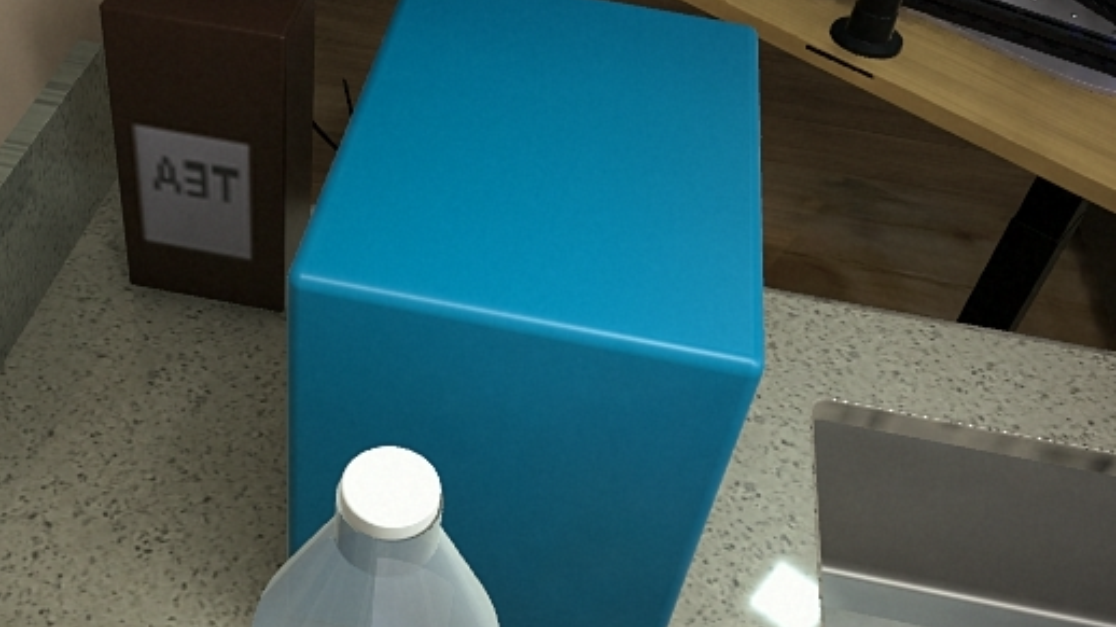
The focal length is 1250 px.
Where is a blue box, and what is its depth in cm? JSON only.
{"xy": [524, 166], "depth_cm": 46.7}
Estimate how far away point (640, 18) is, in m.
0.554
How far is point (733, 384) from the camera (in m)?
0.408
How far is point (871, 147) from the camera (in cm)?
241.8
